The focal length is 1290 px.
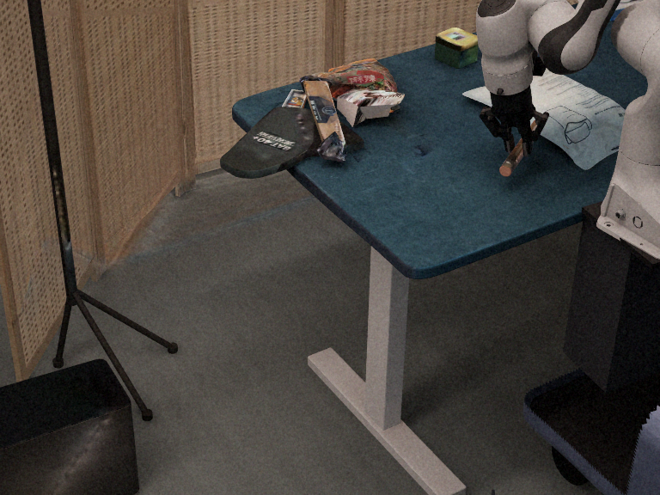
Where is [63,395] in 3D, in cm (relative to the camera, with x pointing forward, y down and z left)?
(269.1, 31.0, 55.8)

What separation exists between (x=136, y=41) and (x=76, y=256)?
57.9 cm

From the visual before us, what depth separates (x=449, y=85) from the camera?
9.196 feet

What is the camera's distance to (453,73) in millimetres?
2850

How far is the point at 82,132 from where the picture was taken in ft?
10.490

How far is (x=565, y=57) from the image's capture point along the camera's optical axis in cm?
220.0

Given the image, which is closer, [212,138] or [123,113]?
[123,113]

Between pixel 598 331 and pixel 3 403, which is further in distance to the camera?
pixel 3 403

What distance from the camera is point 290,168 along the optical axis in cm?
253.8

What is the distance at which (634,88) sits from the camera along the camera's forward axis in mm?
2806

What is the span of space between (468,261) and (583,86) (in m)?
0.626

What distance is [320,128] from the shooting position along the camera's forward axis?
100.06 inches

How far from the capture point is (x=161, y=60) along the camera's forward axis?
11.445 ft

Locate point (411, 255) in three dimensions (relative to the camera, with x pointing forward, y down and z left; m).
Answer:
(2.278, 0.014, -0.144)

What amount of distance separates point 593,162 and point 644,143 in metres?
0.295

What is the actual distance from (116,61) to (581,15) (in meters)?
1.465
